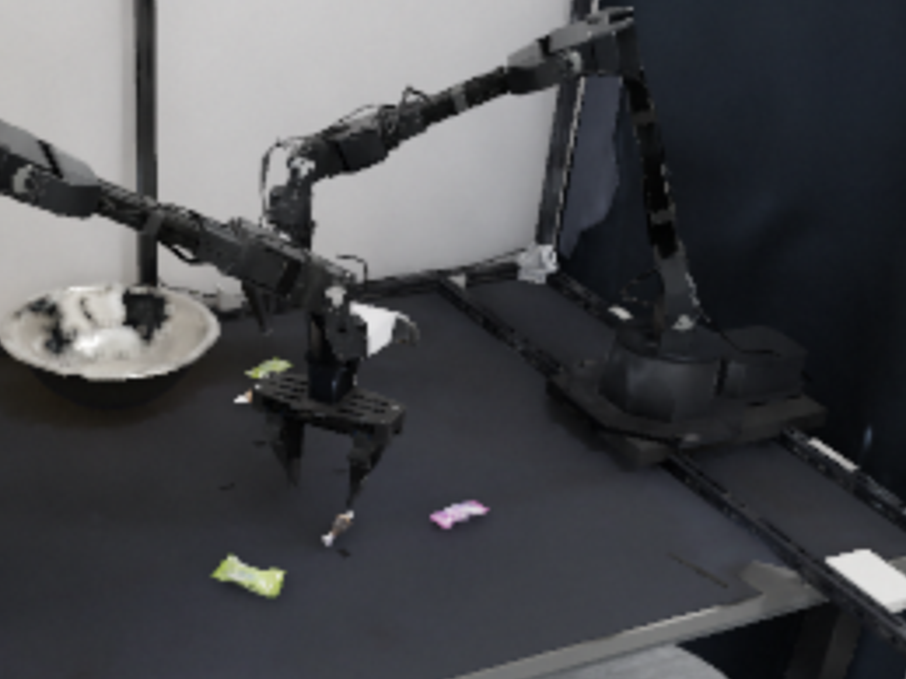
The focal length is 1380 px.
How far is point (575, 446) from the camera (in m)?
1.573
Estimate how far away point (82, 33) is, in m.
1.559
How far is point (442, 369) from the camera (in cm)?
171.9
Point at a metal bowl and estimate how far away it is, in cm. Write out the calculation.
Location: (78, 351)
Edge pixels: (3, 346), (212, 346)
Apparent span = 212 − 3 = 209 px
Real span ≈ 23.4 cm
Depth = focal length × real span ÷ apparent span = 1380 × 23.4 ÷ 209 = 154.5 cm
